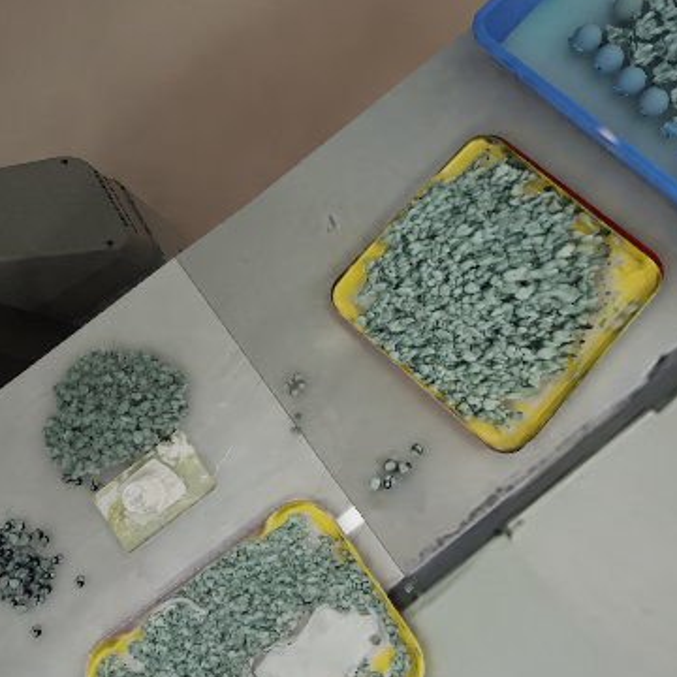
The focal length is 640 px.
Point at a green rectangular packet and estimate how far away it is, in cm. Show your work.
Location: (130, 531)
Endpoints: (110, 524), (199, 456)
Span in the image = √((199 − 110)² + (524 − 456)²) = 112 px
Physical span ≈ 10.7 cm
Depth = focal length × physical span ÷ span in the image = 640 × 10.7 ÷ 112 = 61.1 cm
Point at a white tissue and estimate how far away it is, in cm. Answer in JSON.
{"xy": [328, 659], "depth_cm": 57.4}
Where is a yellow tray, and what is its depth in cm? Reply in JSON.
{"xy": [320, 525], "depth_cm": 60.8}
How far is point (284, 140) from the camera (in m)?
1.51
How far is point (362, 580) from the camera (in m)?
0.59
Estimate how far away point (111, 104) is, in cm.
156.0
